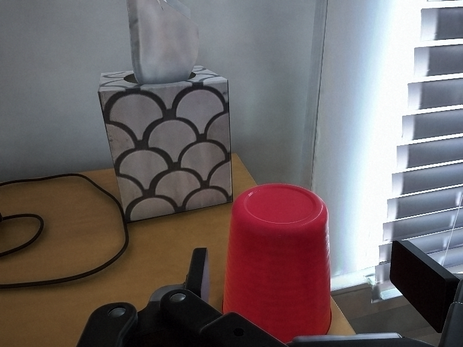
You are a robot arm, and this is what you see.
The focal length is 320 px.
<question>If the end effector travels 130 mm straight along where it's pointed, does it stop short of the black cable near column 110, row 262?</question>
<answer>Nope.</answer>
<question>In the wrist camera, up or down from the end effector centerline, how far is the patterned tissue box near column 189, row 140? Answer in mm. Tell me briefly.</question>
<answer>Around 39 mm up, I think.</answer>
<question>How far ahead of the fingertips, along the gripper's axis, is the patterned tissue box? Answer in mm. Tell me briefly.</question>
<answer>Around 153 mm to go.</answer>
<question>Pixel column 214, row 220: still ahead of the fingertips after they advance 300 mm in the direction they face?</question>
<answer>Nope.</answer>
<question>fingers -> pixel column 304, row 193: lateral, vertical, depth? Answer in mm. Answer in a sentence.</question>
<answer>You'd move 13 mm to the right, 20 mm up and 36 mm forward.</answer>
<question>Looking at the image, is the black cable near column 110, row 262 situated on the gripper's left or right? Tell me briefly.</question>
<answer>Looks like left.</answer>
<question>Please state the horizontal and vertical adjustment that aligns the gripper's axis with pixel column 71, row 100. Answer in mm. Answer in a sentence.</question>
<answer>Move 244 mm to the left and 77 mm up to align with pixel column 71, row 100.</answer>
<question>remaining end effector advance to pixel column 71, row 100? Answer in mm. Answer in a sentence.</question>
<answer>That'd be 297 mm.</answer>
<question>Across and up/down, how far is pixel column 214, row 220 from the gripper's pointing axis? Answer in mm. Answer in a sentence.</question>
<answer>To line the gripper up with pixel column 214, row 220 in its own frame, it should move 47 mm to the left and 40 mm down.</answer>
